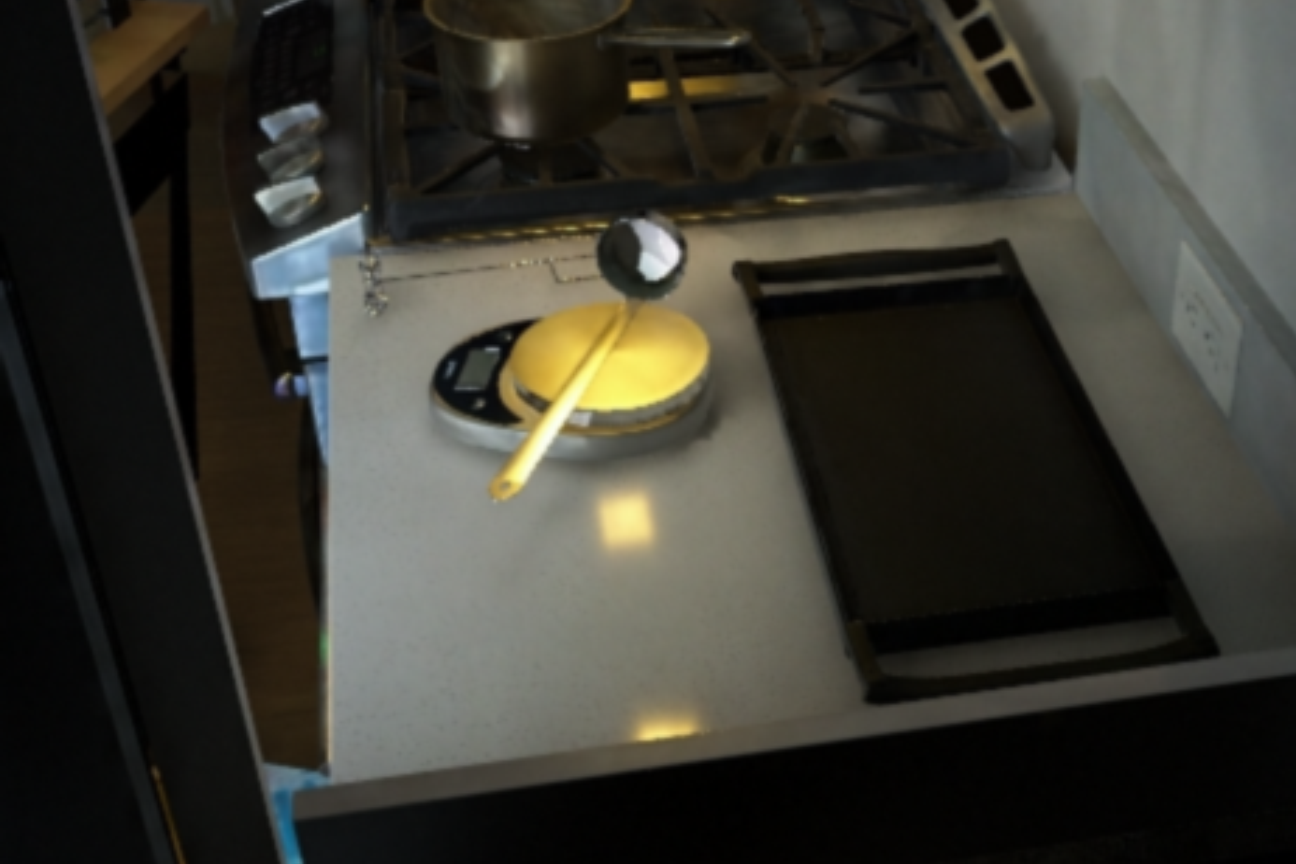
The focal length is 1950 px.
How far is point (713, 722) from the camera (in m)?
1.151
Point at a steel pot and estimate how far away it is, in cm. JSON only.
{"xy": [525, 74], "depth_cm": 158.6}
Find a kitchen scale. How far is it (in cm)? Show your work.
Location: (646, 419)
Endpoints: (597, 376), (689, 436)
Size in pixels = √((689 − 597)² + (436 − 376)²) = 110 px
Actual size ≈ 7.7 cm
Distance from the camera = focal length × actual size ÷ size in pixels = 1950 × 7.7 ÷ 110 = 136.5 cm
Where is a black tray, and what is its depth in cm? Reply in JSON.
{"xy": [974, 503], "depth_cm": 130.3}
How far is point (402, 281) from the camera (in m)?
1.552
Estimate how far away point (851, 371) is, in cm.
142.9
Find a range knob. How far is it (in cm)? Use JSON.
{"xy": [279, 197], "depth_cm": 159.1}
